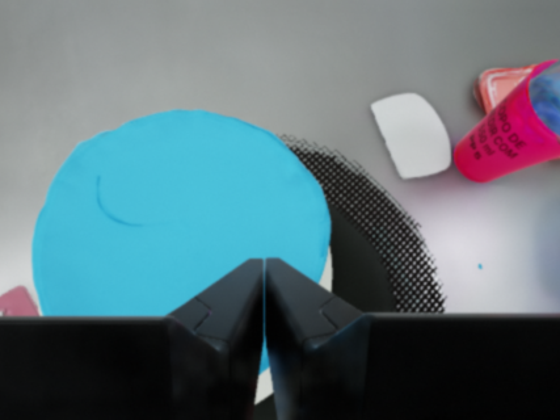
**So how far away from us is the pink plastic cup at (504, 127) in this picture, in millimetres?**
373mm

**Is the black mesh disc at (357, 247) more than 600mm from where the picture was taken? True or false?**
false

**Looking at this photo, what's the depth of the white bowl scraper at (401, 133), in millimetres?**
454mm

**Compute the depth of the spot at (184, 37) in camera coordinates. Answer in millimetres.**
443mm

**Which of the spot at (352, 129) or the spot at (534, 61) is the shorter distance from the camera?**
the spot at (352, 129)

